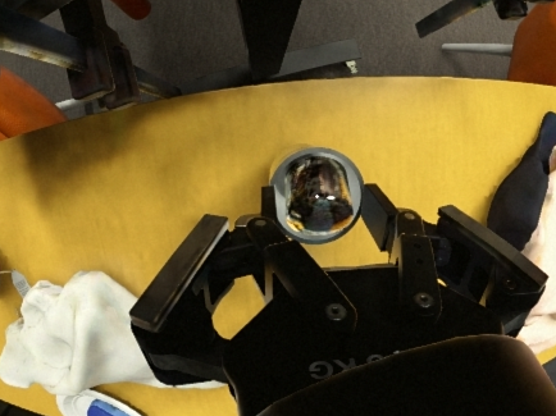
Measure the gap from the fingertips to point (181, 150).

approx 13.5 cm

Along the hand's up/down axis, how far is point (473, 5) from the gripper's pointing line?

Just 13.5 cm up.

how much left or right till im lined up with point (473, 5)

Something like 12.7 cm to the right.

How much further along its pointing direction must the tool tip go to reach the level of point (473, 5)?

Around 5.3 cm forward.

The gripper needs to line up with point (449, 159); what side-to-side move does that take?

Something like 14.3 cm to the right.

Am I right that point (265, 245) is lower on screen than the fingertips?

Yes.

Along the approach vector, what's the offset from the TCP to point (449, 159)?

Still 8.6 cm.

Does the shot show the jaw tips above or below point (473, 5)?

In the shot, the jaw tips are below point (473, 5).

